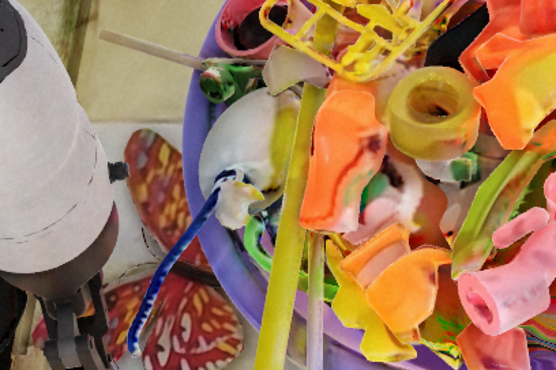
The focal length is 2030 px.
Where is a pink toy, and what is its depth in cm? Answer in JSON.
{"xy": [513, 302], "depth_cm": 101.7}
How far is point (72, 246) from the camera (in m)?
1.031
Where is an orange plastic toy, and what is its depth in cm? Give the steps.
Position in the image: (409, 284)
Edges: (372, 307), (444, 249)
Apparent size = √((444 − 372)² + (307 − 249)²) = 92 px
Actual size ≈ 4.9 cm
Distance from the camera = focal length × actual size / apparent size = 2030 × 4.9 / 92 = 108.1 cm
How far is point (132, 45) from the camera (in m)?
1.190
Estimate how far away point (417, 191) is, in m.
1.090
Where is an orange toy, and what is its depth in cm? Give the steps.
Position in the image: (341, 128)
Edges: (335, 233), (355, 91)
Apparent size = √((355 − 335)² + (233 − 91)²) = 143 px
Actual size ≈ 7.8 cm
Distance from the camera = focal length × actual size / apparent size = 2030 × 7.8 / 143 = 110.7 cm
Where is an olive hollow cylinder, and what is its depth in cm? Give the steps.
Position in the image: (423, 121)
Edges: (389, 114), (479, 114)
Apparent size = 479 − 389 = 90 px
Actual size ≈ 4.7 cm
Distance from the camera = focal length × actual size / apparent size = 2030 × 4.7 / 90 = 106.0 cm
